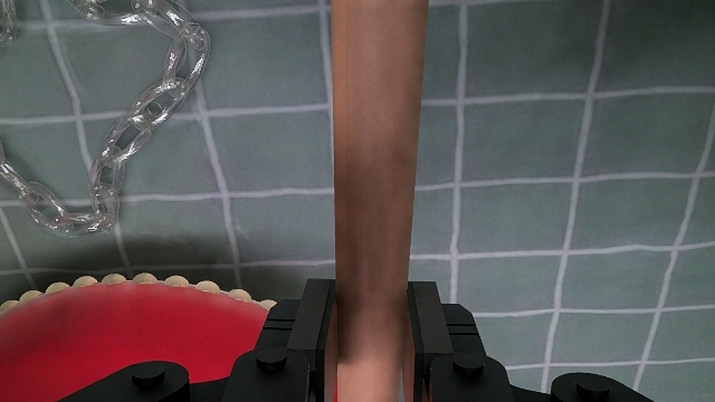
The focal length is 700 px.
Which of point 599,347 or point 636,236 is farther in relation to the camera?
point 599,347

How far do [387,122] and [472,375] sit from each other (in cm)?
4.2

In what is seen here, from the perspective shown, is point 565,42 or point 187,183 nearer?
point 565,42

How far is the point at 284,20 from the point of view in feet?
0.799

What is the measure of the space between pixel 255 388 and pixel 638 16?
0.652 feet

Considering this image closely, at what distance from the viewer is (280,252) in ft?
1.017

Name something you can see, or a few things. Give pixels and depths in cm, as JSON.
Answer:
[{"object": "clear plastic chain", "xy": [164, 16], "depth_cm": 23.1}]

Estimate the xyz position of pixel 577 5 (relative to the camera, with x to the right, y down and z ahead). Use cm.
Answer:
(7.5, -6.7, 24.0)

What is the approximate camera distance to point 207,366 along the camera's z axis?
0.821 ft

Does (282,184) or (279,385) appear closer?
(279,385)

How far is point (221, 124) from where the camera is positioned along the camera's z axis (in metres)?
0.268

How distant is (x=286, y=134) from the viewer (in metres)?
0.273

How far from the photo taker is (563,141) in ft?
0.895

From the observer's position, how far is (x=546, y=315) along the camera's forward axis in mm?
333

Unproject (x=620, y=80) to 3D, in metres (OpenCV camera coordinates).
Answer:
(0.096, -0.044, 0.257)

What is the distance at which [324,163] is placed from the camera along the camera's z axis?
0.921ft

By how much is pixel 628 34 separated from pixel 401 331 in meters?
0.153
